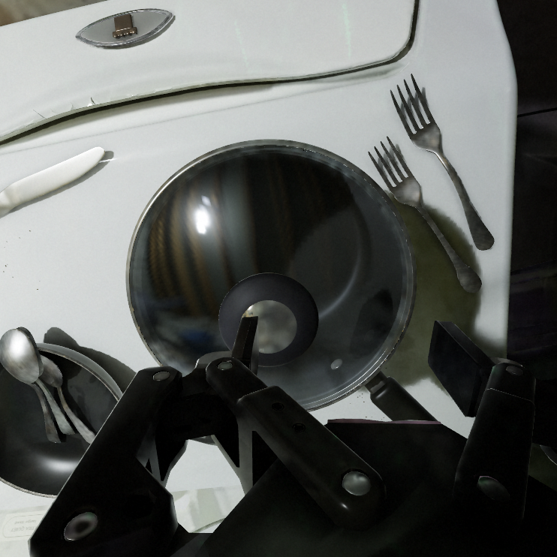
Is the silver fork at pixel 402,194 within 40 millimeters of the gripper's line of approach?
No.
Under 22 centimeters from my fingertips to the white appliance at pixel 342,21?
No.
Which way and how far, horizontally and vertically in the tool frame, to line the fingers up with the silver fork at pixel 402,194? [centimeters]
Right by 8.3 centimeters, up by 3.4 centimeters.
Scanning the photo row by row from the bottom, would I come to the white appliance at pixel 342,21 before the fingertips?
No.
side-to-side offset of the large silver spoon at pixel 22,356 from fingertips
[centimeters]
Left by 28.6 centimeters.
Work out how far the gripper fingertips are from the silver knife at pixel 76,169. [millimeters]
306 millimeters.
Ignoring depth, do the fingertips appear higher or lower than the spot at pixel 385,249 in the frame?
Lower.
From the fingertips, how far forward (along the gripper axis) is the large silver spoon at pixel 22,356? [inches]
6.6 inches.
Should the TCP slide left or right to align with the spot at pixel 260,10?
Left.
